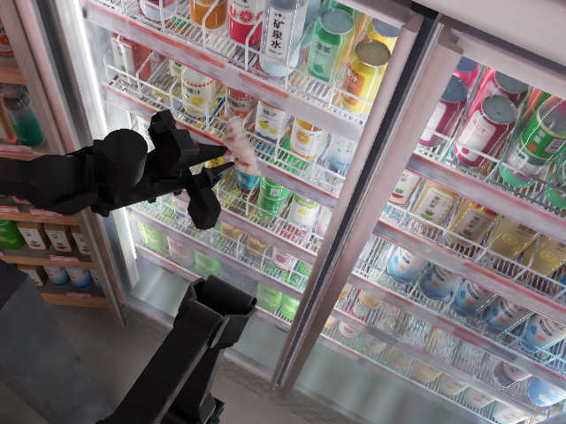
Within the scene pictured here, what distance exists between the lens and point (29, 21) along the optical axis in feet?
3.399

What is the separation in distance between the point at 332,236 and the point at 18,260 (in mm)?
1357

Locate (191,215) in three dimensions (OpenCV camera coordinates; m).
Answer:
(-0.133, 0.006, 0.911)

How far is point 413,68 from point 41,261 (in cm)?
164.7

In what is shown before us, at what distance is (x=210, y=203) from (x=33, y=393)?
839mm

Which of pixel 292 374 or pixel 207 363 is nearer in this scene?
pixel 207 363

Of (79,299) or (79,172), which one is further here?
(79,299)

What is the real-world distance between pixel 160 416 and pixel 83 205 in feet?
1.083

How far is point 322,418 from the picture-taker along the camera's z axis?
86.66 inches

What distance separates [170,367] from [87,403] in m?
1.353

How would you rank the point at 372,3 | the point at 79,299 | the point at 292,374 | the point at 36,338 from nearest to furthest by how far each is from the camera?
the point at 372,3 → the point at 36,338 → the point at 292,374 → the point at 79,299

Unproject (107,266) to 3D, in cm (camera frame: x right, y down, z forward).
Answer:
(-53.5, 16.6, 191.1)

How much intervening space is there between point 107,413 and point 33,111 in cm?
115.3

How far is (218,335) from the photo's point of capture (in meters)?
0.697

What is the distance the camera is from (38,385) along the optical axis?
4.699 ft

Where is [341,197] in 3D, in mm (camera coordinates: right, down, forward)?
(91, -23, 968)

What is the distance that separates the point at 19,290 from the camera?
1.133 m

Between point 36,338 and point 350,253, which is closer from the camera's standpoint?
point 350,253

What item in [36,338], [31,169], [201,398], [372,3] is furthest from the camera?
[36,338]

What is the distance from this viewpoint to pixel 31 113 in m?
1.425

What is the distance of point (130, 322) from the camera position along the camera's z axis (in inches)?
93.27

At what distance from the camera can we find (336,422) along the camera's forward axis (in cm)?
214.2

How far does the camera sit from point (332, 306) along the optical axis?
129.9cm
